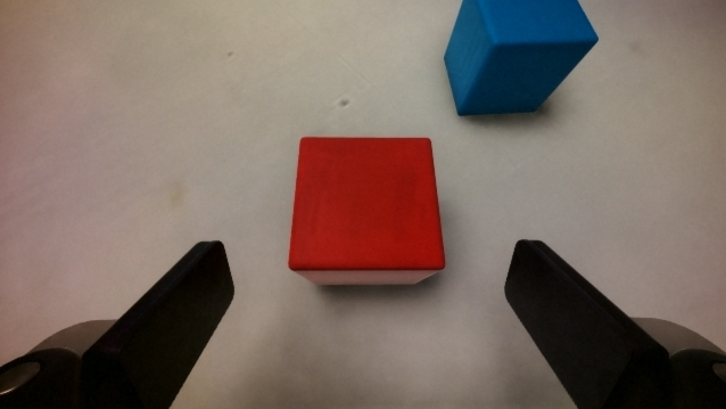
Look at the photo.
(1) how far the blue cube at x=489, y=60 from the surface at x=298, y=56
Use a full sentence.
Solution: A straight line from the blue cube at x=489, y=60 to the surface at x=298, y=56 would be 0.123 m long.
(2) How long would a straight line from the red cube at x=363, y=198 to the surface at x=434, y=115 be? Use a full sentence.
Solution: The vector from the red cube at x=363, y=198 to the surface at x=434, y=115 has a length of 0.102 m.
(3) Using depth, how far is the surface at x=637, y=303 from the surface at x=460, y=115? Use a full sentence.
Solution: The distance separating the surface at x=637, y=303 and the surface at x=460, y=115 is roughly 0.129 m.
